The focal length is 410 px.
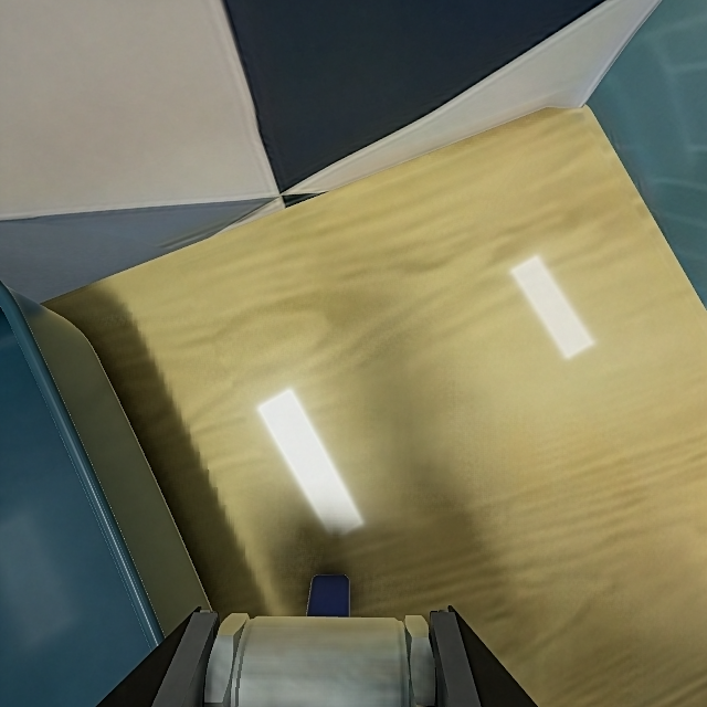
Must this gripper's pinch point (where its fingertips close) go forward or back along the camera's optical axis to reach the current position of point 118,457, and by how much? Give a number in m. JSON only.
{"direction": "forward", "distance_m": 0.051}

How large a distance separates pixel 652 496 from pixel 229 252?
238 mm

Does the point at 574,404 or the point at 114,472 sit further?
the point at 574,404

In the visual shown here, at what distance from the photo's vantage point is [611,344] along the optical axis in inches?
8.09

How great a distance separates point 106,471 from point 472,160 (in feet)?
0.72

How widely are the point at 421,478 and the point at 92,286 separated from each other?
0.19 meters

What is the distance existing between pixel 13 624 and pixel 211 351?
0.492 feet

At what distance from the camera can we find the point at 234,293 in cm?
20.9

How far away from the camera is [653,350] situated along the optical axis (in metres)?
0.20

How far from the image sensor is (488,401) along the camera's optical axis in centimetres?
20.2

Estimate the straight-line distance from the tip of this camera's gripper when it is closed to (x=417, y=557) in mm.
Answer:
91

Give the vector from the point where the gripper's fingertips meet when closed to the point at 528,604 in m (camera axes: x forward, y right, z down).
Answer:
(0.079, 0.088, 0.038)

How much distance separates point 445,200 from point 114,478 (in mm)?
196

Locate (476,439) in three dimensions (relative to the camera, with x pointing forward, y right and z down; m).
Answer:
(0.200, 0.059, 0.041)

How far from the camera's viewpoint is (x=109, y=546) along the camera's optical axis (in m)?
0.13

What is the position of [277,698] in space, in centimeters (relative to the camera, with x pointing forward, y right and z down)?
(9.1, -1.7, 7.6)

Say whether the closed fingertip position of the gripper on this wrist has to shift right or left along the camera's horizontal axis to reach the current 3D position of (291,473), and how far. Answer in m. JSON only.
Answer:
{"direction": "left", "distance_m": 0.022}

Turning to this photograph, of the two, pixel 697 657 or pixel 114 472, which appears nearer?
pixel 114 472

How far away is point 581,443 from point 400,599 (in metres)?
0.11

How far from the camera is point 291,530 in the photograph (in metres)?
0.19

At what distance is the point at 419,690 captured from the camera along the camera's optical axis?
91mm

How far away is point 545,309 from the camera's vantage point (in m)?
0.21

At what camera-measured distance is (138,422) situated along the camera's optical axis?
20.1 centimetres

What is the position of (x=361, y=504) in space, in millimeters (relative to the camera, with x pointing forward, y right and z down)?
(196, 4, 71)
